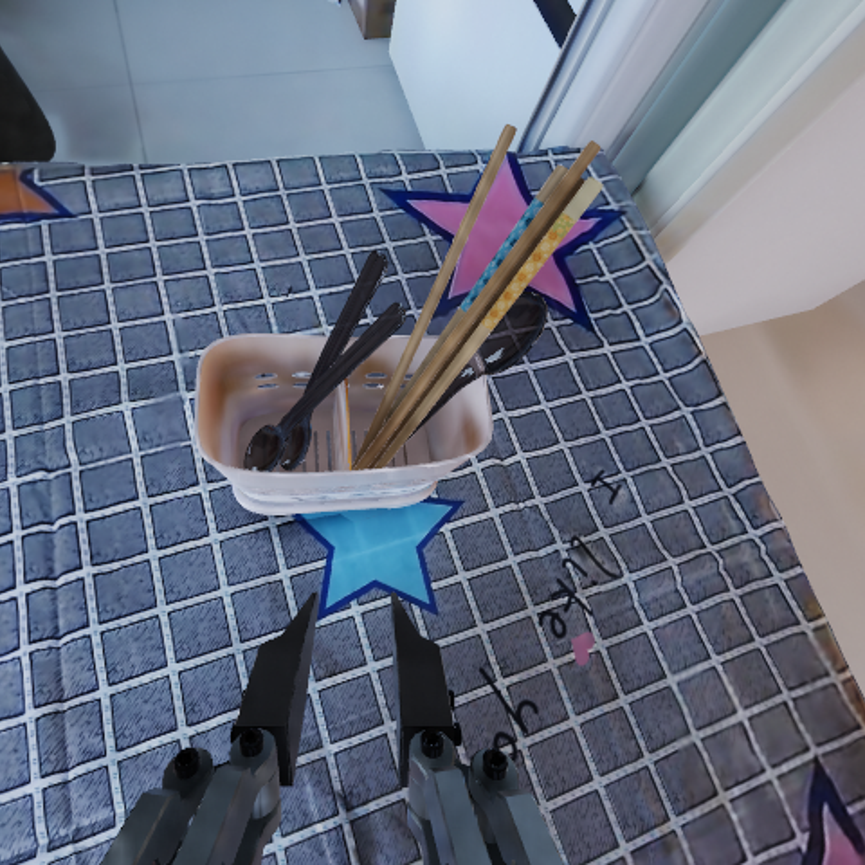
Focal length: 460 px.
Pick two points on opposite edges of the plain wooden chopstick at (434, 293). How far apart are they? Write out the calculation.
Physical span ≈ 21.0 cm
Opposite edges: (358, 462), (511, 126)
Apparent span = √((511 - 358)² + (462 - 126)²) = 369 px
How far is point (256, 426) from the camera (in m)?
0.36
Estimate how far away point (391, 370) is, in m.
0.31
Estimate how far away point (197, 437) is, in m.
0.24
